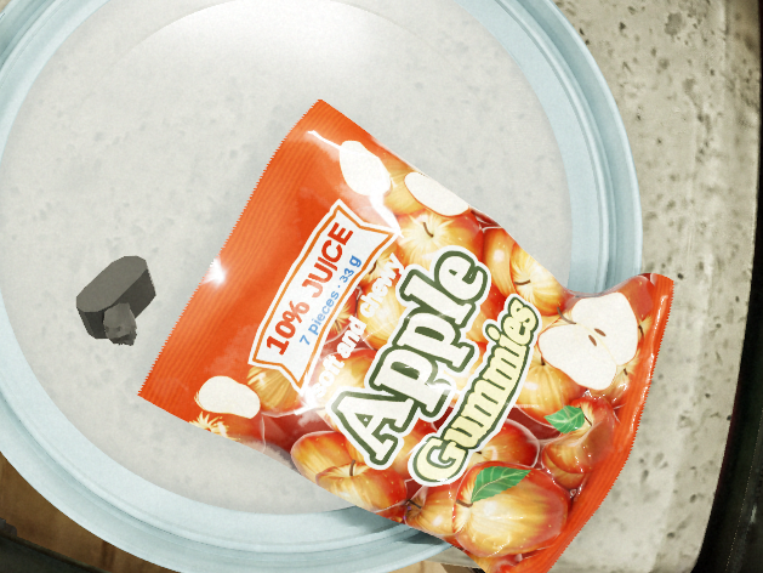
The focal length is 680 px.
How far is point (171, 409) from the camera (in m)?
0.179
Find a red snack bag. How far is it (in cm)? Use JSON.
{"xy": [417, 328], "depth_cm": 17.7}
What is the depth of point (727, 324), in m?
0.209
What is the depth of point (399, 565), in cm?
16.8
